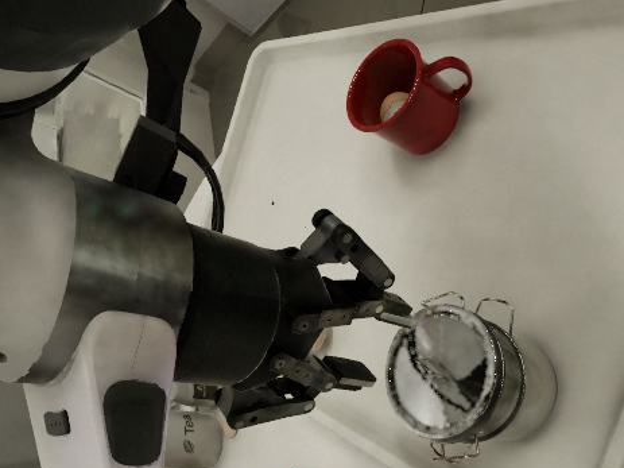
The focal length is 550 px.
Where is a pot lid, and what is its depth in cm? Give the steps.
Location: (435, 391)
Endpoints: (441, 303), (441, 438)
Apparent size = 438 - 303 = 135 px
Actual size ~ 10.0 cm
Depth = focal length * actual size / apparent size = 550 * 10.0 / 135 = 40.7 cm
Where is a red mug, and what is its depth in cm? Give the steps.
Location: (427, 134)
Endpoints: (354, 75), (459, 116)
Apparent size = sqrt((459 - 354)**2 + (116 - 75)**2) = 113 px
Actual size ~ 11.4 cm
Depth = focal length * actual size / apparent size = 550 * 11.4 / 113 = 55.5 cm
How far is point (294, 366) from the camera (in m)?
0.304
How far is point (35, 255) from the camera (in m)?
0.176
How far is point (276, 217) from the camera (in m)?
0.743
